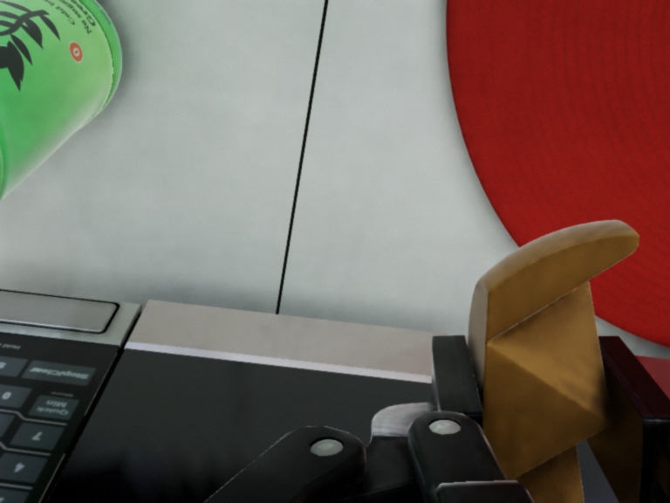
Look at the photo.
What's the distance from my viewpoint to the spot at [495, 54]?
Answer:
355 mm
If I'm looking through this camera, how far away is the spot at [64, 19]?
Answer:
313 mm
How much distance separates the camera from the spot at [604, 98]?
Answer:
362 mm
What is the distance between the camera and the spot at [49, 49]?
Answer:
291 mm
